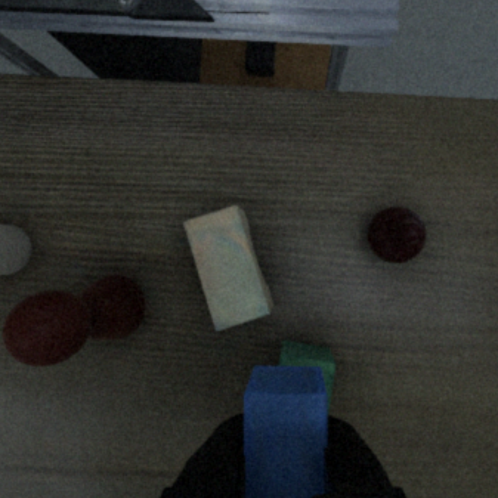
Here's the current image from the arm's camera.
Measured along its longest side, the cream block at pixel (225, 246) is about 5.9 cm.
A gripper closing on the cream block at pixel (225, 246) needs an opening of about 3.1 cm.
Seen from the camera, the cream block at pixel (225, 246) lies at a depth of 18.7 cm.
